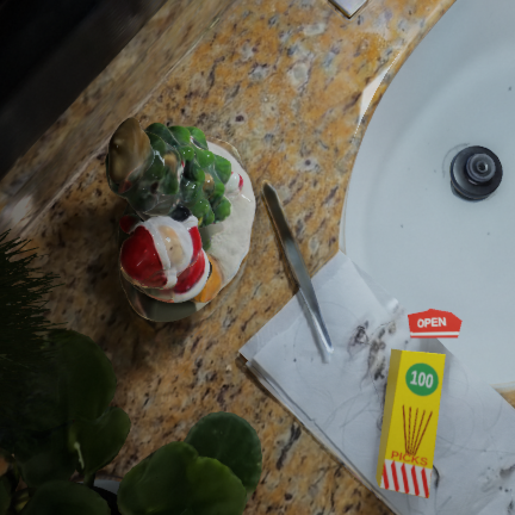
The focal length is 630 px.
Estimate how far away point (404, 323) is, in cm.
40.2
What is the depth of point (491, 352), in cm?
48.8
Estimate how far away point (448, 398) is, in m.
0.396
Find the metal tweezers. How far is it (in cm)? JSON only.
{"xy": [303, 283], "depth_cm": 39.6}
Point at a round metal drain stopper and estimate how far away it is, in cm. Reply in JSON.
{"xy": [470, 169], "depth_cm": 57.1}
